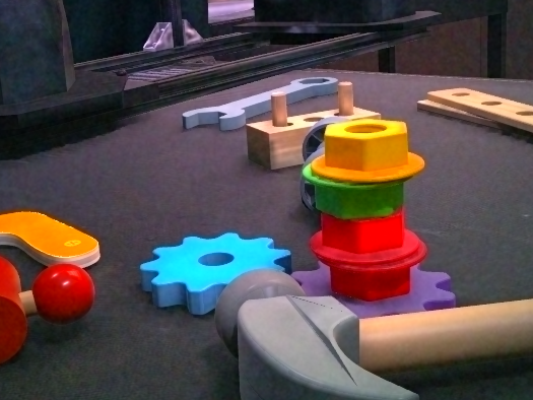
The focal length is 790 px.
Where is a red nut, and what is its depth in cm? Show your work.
Position in the image: (372, 250)
Edge pixels: (309, 241), (413, 232)
Size in the image = sqrt((413 - 309)**2 + (241 - 232)**2) = 104 px
Physical size ~ 3.3 cm
Depth = focal length * physical size / size in the image = 790 * 3.3 / 104 = 25.1 cm
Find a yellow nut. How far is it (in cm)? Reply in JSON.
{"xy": [350, 140], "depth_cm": 23.2}
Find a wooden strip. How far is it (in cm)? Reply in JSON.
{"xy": [528, 119], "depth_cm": 44.9}
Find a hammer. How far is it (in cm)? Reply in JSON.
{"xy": [281, 360], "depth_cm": 17.7}
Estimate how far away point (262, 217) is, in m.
0.355
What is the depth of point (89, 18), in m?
0.865
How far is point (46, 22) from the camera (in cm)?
53.8
